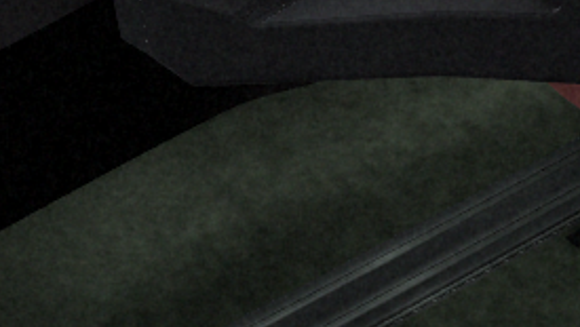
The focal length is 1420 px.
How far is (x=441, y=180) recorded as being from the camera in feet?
4.68

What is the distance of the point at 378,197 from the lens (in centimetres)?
141.6

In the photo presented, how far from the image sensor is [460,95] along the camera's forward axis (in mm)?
1522

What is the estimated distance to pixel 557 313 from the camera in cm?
128.0

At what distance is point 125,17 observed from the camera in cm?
21.1

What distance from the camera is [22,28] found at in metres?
0.22

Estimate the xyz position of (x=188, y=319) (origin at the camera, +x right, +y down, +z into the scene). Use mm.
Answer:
(-93, 144, 1316)

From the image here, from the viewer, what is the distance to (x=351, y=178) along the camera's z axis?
144.0 centimetres

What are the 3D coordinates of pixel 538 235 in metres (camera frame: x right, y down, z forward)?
(0.235, 0.068, 1.334)

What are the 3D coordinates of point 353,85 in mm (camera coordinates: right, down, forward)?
(69, -85, 1551)

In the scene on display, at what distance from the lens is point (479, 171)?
143.0cm

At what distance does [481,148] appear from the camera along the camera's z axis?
4.776ft

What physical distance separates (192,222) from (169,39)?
3.990 feet
